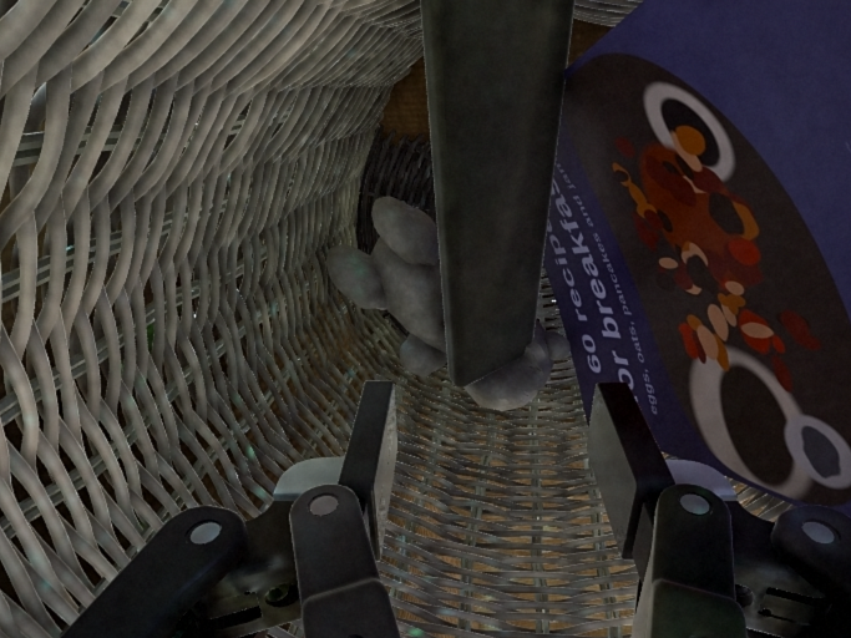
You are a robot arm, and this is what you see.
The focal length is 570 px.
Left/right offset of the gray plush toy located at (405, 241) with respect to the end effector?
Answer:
0.031m to the left
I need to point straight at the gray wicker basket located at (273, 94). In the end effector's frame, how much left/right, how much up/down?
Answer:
0.059m to the left, 0.068m up
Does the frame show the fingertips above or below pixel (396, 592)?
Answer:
above
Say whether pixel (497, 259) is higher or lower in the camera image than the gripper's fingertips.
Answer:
higher
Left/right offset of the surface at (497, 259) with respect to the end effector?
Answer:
0.006m to the right
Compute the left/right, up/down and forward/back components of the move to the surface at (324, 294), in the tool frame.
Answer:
0.073m to the left, 0.028m down, 0.133m forward
